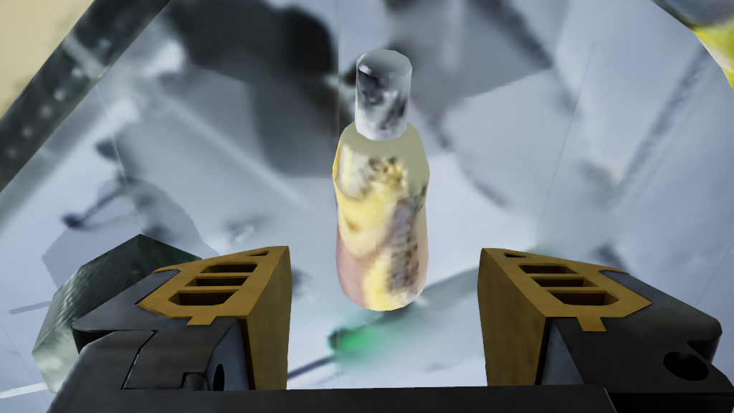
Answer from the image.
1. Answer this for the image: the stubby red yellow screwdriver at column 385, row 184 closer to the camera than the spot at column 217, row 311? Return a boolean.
False
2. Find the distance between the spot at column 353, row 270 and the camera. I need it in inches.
7.4 inches
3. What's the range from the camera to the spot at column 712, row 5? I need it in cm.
13.0 centimetres
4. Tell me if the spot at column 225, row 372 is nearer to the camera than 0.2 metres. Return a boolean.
True
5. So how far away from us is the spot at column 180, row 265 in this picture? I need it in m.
0.134 metres
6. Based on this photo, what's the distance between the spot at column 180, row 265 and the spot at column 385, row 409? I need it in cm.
7.5 centimetres
